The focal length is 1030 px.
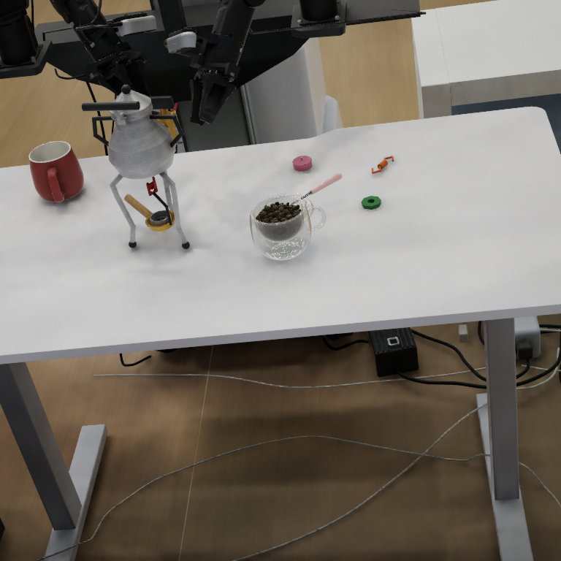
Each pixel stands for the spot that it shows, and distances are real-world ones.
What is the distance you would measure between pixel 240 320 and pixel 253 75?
0.82 m

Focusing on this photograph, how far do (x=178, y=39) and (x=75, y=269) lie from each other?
424mm

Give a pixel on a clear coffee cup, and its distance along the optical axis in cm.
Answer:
[297,235], 162.5 cm

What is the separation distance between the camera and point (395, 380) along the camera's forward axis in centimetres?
249.7

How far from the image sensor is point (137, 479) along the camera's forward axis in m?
2.37

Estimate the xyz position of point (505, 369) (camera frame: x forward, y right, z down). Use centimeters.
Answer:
(189.8, 41.7, 16.4)

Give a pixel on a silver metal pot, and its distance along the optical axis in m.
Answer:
(146, 156), 1.627 m

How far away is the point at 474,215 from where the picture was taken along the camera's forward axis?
1.69m

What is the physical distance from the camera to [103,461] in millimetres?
2431

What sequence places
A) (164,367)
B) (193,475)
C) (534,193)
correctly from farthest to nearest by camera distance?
1. (164,367)
2. (193,475)
3. (534,193)

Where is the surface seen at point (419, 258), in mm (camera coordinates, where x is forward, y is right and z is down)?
(1614, 219, -34)

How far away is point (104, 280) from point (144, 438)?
86.0 centimetres

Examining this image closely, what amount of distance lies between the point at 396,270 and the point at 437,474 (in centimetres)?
79.1

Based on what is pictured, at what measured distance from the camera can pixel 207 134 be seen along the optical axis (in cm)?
241.9

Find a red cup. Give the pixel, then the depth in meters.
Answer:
[50,164], 1.888 meters

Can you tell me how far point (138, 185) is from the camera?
6.388ft

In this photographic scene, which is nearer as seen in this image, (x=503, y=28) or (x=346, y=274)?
(x=346, y=274)

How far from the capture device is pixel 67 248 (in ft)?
5.91

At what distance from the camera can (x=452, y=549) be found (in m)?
2.07

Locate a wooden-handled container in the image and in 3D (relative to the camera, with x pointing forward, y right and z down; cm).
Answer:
(169,225), at (173.6, -18.8, -9.3)

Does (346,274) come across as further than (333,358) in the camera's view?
No
